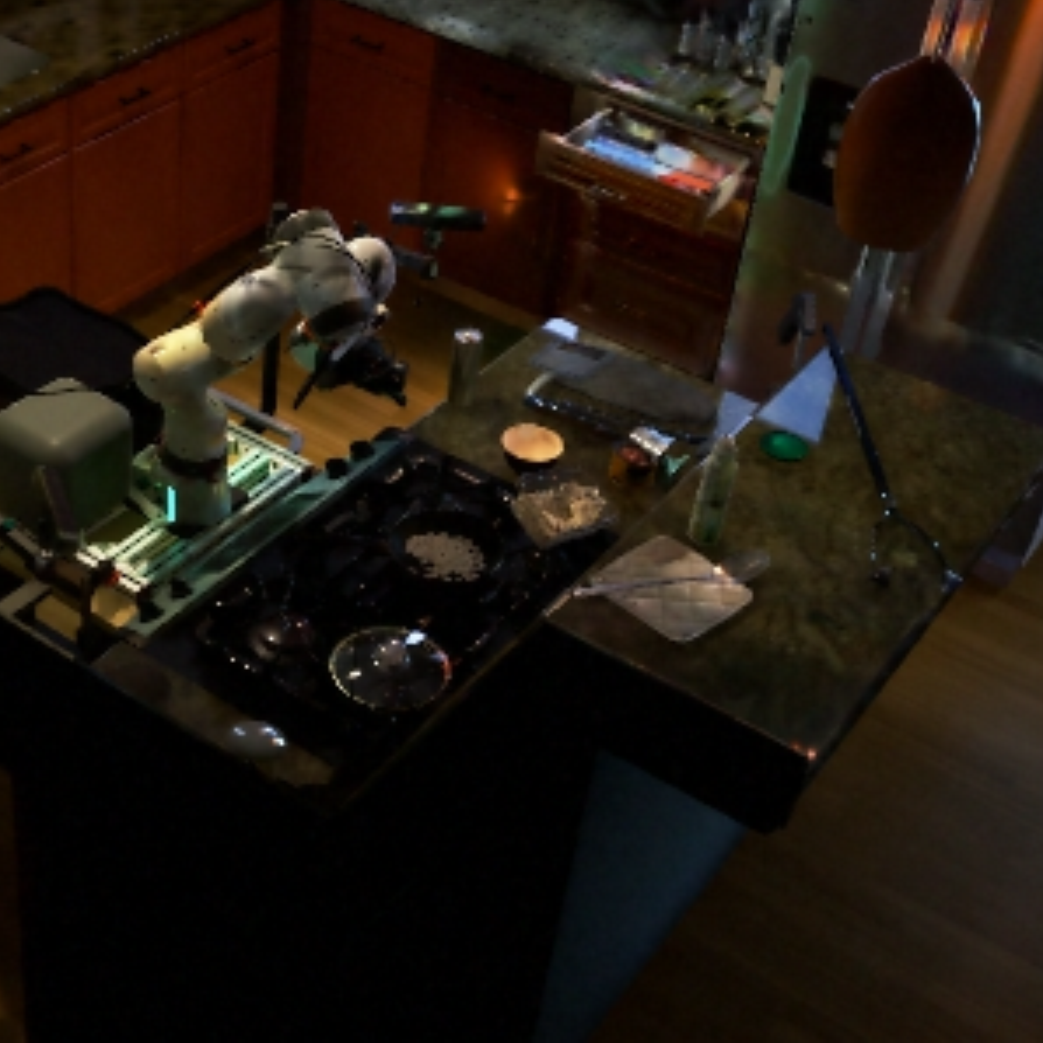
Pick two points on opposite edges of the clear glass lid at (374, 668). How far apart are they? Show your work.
Real size ≈ 19.2 cm
Edge pixels: (329, 668), (450, 668)
Size in pixels = 450 − 329 = 121 px
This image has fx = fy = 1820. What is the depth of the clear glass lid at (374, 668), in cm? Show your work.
Distance = focal length × real size ÷ size in pixels = 1820 × 19.2 ÷ 121 = 288.8 cm
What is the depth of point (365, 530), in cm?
325.9
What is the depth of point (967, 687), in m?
4.390
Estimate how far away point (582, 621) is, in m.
2.850
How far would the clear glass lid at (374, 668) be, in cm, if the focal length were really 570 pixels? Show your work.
Distance = focal length × real size ÷ size in pixels = 570 × 19.2 ÷ 121 = 90.4 cm
